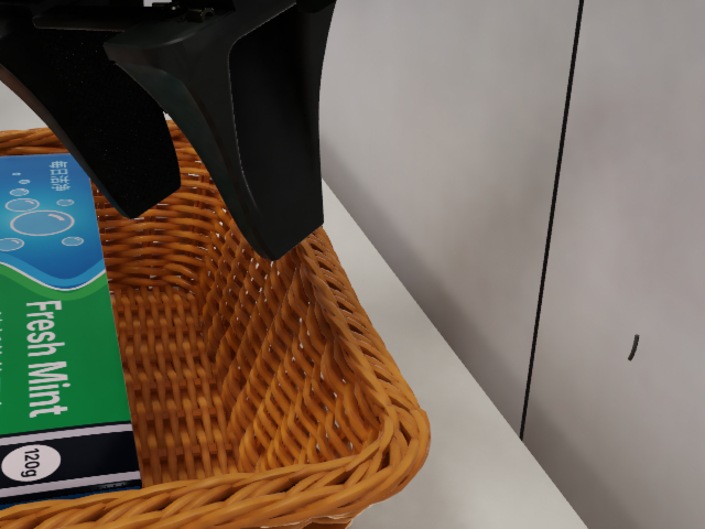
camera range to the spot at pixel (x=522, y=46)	40 cm
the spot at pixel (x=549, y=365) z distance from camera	41 cm
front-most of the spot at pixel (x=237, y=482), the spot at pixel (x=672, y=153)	The spot at pixel (x=237, y=482)
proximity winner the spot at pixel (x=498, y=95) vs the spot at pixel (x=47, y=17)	The spot at pixel (x=47, y=17)
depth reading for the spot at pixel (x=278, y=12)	22 cm
